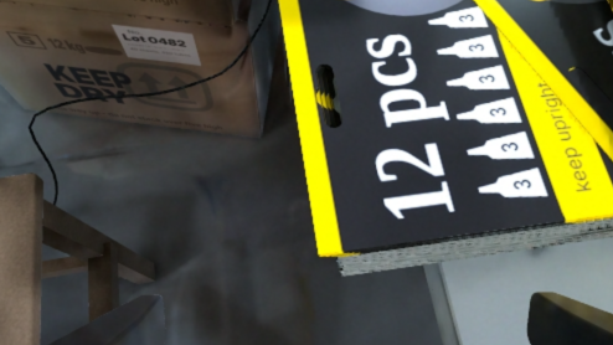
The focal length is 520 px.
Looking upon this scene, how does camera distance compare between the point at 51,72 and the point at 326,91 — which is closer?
the point at 326,91

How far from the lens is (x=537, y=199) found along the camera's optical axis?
0.566 feet

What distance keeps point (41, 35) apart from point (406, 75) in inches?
32.44

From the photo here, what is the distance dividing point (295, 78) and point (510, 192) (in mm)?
84

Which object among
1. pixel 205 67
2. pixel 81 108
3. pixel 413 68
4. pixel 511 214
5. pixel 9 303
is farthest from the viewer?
pixel 81 108

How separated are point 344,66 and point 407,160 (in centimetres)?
4.3

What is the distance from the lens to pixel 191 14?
731 mm

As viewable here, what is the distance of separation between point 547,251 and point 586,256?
0.015 meters

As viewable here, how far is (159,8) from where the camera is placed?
2.386 feet

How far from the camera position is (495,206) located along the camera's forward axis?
17.1 centimetres

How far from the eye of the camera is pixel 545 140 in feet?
0.595

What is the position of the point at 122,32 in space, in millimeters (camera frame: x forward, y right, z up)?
(809, -286, 217)

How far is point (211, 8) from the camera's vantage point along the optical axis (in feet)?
2.341

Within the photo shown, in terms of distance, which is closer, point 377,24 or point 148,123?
point 377,24

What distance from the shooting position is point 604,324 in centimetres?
8.7

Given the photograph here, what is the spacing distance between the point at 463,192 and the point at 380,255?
0.113 feet

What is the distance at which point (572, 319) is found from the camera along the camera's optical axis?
0.301ft

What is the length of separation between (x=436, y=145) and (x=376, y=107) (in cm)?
2.5

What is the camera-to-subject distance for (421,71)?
19.2 centimetres

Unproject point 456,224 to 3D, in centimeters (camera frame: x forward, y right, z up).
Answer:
(16.9, 4.8, -1.7)

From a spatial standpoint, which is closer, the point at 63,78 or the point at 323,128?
the point at 323,128

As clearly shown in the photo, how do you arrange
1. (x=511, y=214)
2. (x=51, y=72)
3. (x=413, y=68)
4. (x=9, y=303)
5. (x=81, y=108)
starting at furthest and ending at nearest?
(x=81, y=108) > (x=51, y=72) > (x=9, y=303) > (x=413, y=68) > (x=511, y=214)

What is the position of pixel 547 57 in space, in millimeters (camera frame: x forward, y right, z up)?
(194, 90, 43)
